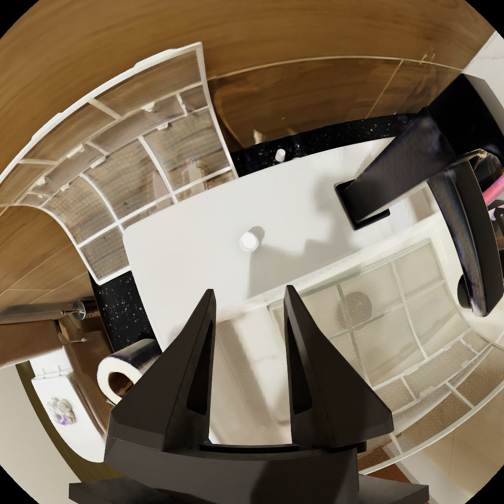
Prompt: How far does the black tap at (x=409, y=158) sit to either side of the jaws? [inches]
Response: 3.4 in to the right

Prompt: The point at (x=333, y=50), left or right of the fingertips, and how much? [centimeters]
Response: 9.5 cm to the right

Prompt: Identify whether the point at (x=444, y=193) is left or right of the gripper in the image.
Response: Right

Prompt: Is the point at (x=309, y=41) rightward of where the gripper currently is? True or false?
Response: True

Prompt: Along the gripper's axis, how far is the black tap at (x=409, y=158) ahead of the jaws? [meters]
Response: 0.036 m

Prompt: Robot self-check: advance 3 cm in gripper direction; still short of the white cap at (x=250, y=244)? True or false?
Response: True

